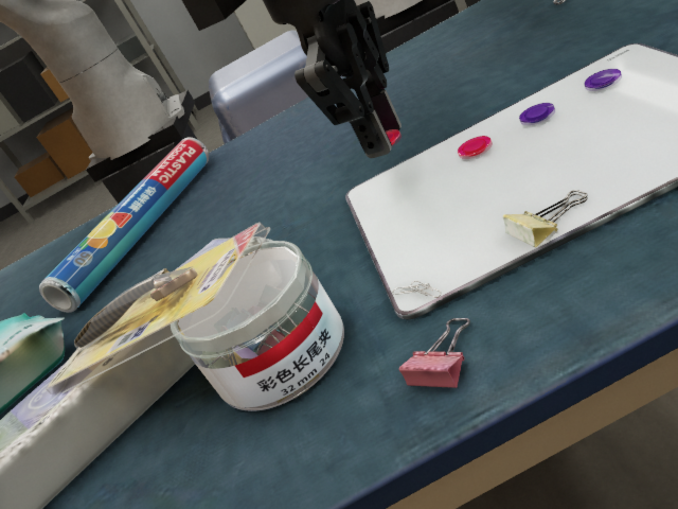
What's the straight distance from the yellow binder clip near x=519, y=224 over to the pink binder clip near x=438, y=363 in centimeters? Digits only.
11.8
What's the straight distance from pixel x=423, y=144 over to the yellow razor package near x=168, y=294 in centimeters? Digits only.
32.0
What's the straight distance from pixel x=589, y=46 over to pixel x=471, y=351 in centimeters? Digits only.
41.2
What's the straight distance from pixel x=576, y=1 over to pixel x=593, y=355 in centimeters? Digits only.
56.9
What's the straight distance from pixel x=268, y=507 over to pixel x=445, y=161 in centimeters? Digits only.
34.0
